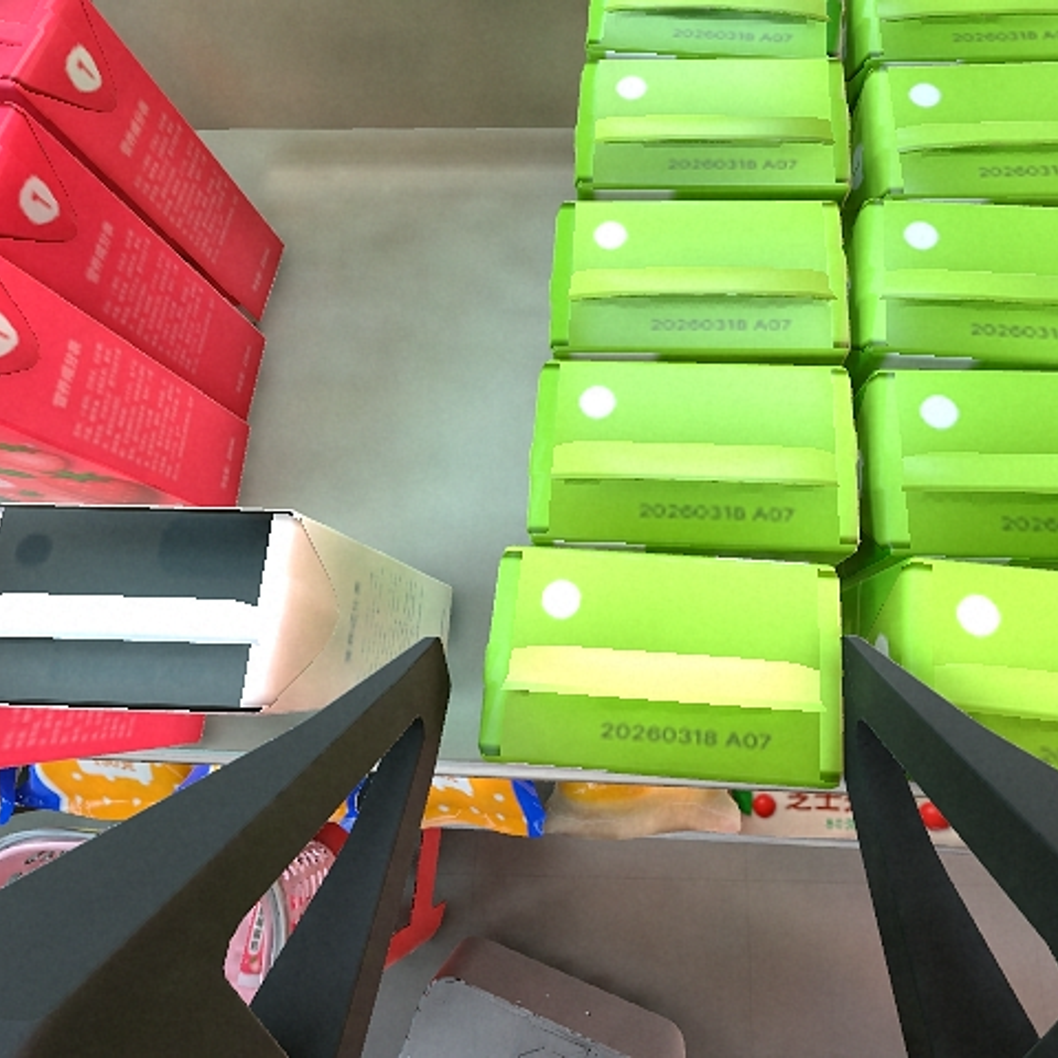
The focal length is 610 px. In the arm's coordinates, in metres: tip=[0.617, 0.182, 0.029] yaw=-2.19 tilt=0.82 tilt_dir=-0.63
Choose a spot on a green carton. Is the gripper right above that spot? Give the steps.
Green carton: pixel (706, 113)
Spot straight below the gripper: (637, 673)
Offset right in the image ≈ 0.016 m
Offset up in the image ≈ 0.128 m
Image right, in the arm's axes = (cos(yaw), sin(yaw)) = (cos(-2.19), sin(-2.19)) = (-0.580, -0.814)
Image up, in the arm's axes = (-sin(yaw), cos(yaw)) = (0.814, -0.580)
Move = offset right * image right + offset up * image up = 0.016 * (-0.580, -0.814) + 0.128 * (0.814, -0.580) = (0.095, -0.087) m
Goal = tip + move = (0.617, 0.182) + (0.095, -0.087) = (0.712, 0.095) m
Length of the move = sqrt(0.095^2 + (-0.087)^2) = 0.129 m
Lined up (within 0.02 m)? 0.129 >= 0.02, so no
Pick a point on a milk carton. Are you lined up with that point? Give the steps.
Milk carton: pixel (223, 583)
Spot straight below the gripper: (637, 673)
Offset right in the image ≈ -0.079 m
Offset up in the image ≈ 0.013 m
Image right, in the arm's axes = (cos(yaw), sin(yaw)) = (cos(-2.19), sin(-2.19)) = (-0.580, -0.814)
Image up, in the arm's axes = (-sin(yaw), cos(yaw)) = (0.814, -0.580)
Move = offset right * image right + offset up * image up = -0.079 * (-0.580, -0.814) + 0.013 * (0.814, -0.580) = (0.056, 0.057) m
Goal = tip + move = (0.617, 0.182) + (0.056, 0.057) = (0.673, 0.239) m
Length of the move = sqrt(0.056^2 + 0.057^2) = 0.080 m
Lined up (within 0.02 m)? 0.080 >= 0.02, so no
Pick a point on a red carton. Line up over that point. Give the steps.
Red carton: pixel (1, 159)
Spot straight below the gripper: (637, 673)
Offset right in the image ≈ -0.155 m
Offset up in the image ≈ 0.116 m
Image right, in the arm's axes = (cos(yaw), sin(yaw)) = (cos(-2.19), sin(-2.19)) = (-0.580, -0.814)
Image up, in the arm's axes = (-sin(yaw), cos(yaw)) = (0.814, -0.580)
Move = offset right * image right + offset up * image up = -0.155 * (-0.580, -0.814) + 0.116 * (0.814, -0.580) = (0.184, 0.059) m
Goal = tip + move = (0.617, 0.182) + (0.184, 0.059) = (0.801, 0.241) m
Length of the move = sqrt(0.184^2 + 0.059^2) = 0.193 m
Lined up before moving (within 0.02 m)? 0.193 >= 0.02, so no
